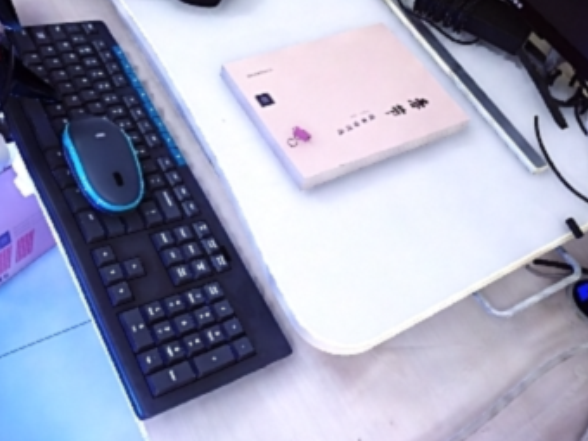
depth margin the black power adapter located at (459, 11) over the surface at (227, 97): 110 mm
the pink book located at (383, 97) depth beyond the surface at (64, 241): 120 mm
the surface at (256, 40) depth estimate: 714 mm
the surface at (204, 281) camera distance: 578 mm
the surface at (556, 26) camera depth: 666 mm
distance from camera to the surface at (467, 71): 759 mm
